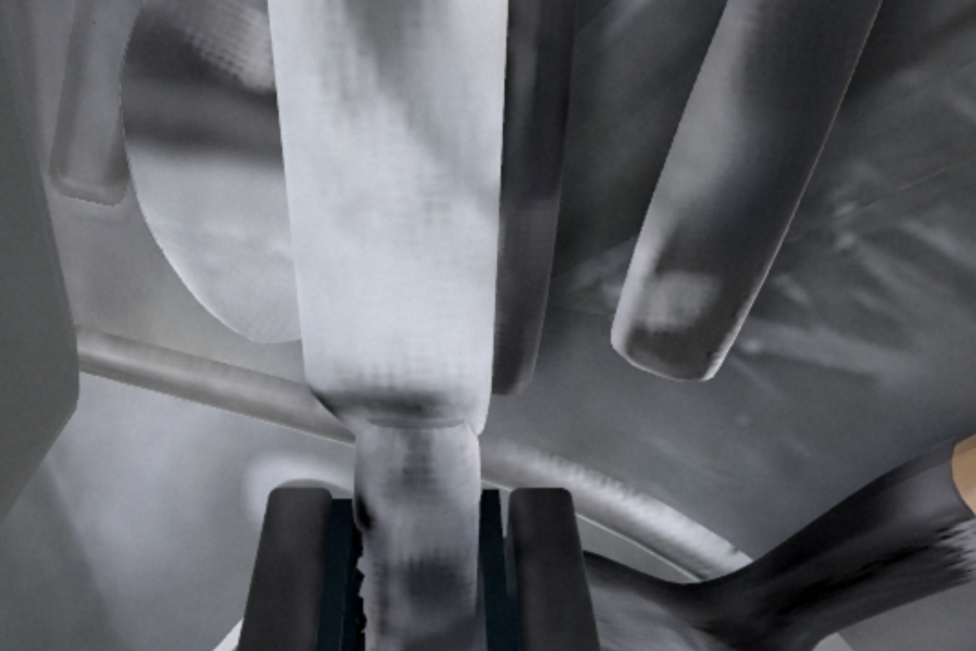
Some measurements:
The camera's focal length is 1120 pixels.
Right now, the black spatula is 7.8 centimeters from the gripper tips.
